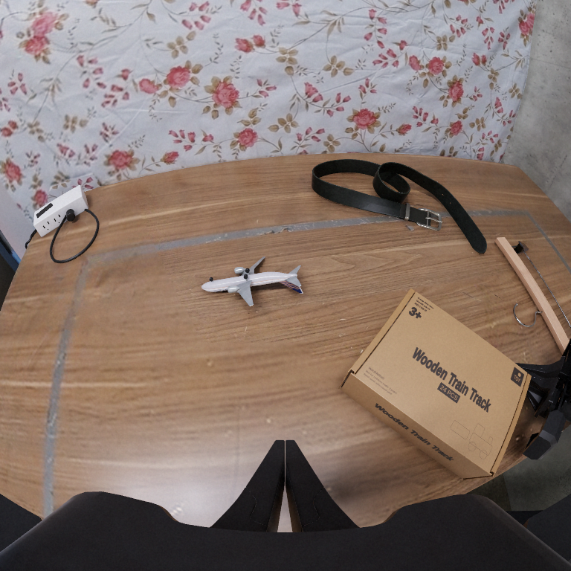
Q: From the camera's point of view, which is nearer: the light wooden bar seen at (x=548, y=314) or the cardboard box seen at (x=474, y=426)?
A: the cardboard box
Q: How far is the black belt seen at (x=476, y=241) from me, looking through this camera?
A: roughly 0.475 m
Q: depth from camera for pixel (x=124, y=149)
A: roughly 0.561 m
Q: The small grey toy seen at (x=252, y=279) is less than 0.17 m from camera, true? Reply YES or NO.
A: NO
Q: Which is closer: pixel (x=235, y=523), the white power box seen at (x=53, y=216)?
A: pixel (x=235, y=523)
